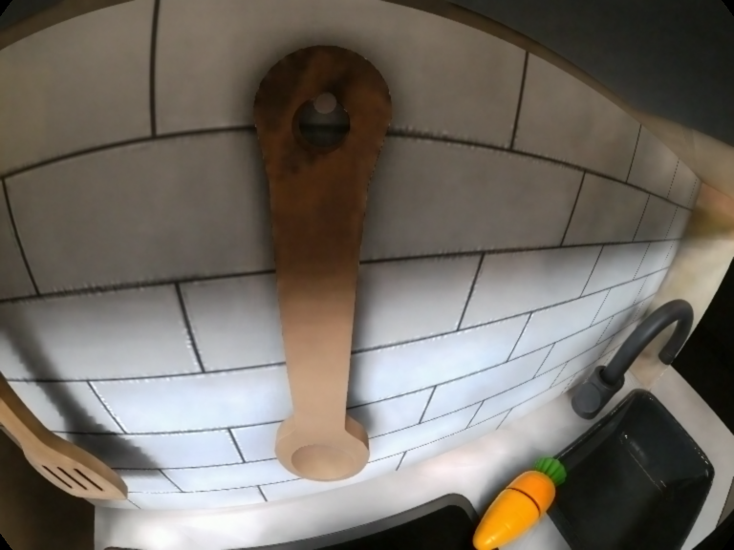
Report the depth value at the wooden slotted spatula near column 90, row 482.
~7.1 cm
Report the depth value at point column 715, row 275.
~18.1 cm
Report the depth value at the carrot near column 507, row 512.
~14.5 cm
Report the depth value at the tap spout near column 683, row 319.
~18.5 cm
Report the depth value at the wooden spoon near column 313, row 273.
~5.9 cm
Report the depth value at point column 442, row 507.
~17.4 cm
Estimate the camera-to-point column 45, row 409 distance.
~7.1 cm
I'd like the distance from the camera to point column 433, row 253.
~9.7 cm
